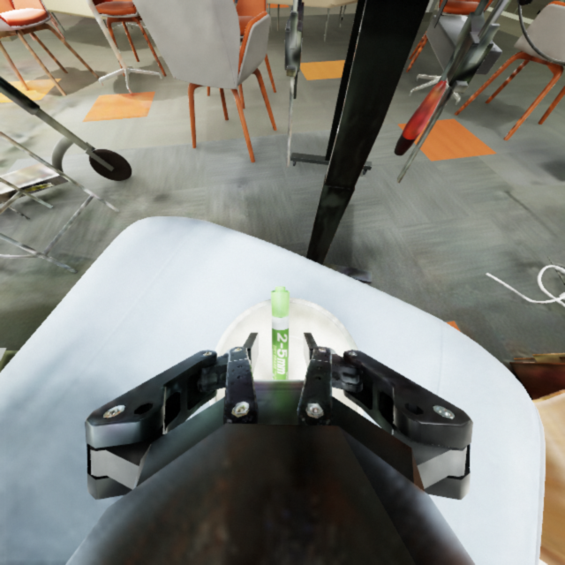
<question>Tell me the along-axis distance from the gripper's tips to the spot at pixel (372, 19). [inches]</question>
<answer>About 3.5 in</answer>
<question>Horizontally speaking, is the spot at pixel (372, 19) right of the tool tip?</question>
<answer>Yep</answer>
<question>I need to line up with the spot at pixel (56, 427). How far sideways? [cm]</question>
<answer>Left 22.8 cm</answer>
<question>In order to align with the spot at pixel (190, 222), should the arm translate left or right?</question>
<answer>Left</answer>
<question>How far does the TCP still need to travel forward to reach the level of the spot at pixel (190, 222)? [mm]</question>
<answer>About 113 mm</answer>
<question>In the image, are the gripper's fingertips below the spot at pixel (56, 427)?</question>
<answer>Nope</answer>
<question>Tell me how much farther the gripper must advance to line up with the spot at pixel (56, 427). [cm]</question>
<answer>About 0.5 cm</answer>
